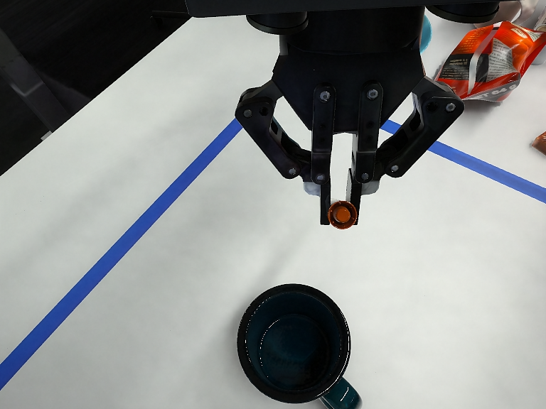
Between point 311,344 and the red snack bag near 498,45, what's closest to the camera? point 311,344
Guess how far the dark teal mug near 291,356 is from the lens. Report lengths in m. 0.398
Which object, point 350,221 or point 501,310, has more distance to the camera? point 501,310
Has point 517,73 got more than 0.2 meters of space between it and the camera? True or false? True.
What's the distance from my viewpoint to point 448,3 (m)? 0.103
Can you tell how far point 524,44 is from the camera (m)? 0.516
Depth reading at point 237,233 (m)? 0.489
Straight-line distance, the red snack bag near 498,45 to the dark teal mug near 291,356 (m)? 0.509
